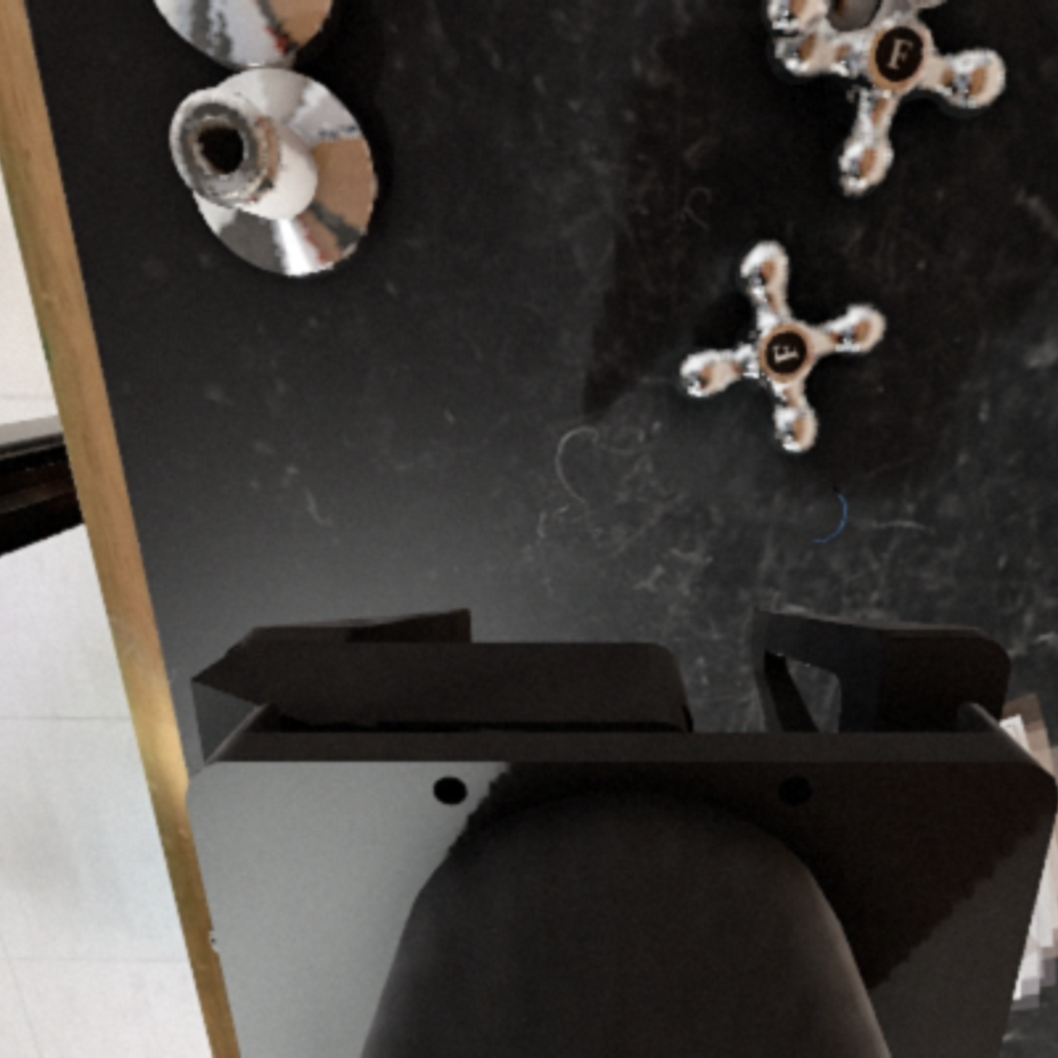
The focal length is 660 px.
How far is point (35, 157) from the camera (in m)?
0.208
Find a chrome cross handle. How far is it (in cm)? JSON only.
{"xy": [771, 361], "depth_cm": 20.1}
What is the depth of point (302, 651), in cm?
10.0
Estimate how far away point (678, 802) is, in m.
0.076
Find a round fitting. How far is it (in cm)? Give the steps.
Location: (297, 226)
Opposite edges: (201, 214), (367, 131)
Span in the image = √((367 - 201)² + (214 - 131)²) = 186 px
Physical span ≈ 5.7 cm
Distance from the camera = focal length × physical span / span in the image = 660 × 5.7 / 186 = 20.2 cm
